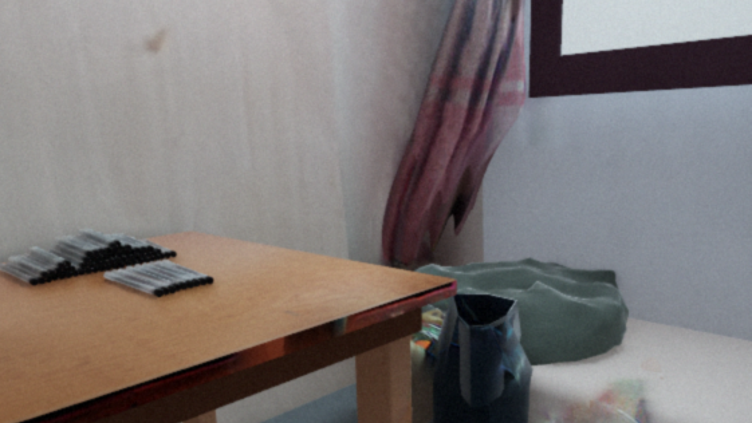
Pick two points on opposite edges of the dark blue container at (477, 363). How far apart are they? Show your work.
Physical size ~ 19.0 cm
Edges: (435, 368), (530, 377)
Size in the image = sqrt((530 - 435)**2 + (377 - 368)**2) = 95 px
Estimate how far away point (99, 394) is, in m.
0.487
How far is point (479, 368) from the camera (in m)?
1.086
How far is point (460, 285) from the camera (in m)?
1.553
